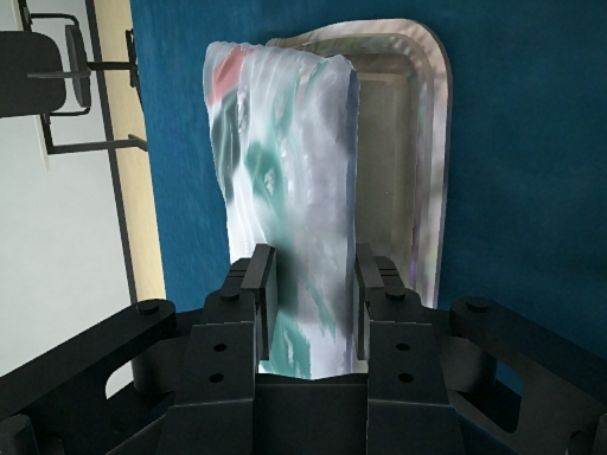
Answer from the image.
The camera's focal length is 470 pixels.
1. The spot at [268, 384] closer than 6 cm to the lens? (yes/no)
No.
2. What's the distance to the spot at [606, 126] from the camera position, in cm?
9.9 cm.
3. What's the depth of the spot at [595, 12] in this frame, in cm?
9.7 cm.
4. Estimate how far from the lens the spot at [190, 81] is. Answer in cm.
32.8 cm.
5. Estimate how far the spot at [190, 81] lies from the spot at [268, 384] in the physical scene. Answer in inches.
11.2 in.
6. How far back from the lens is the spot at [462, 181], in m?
0.135 m.
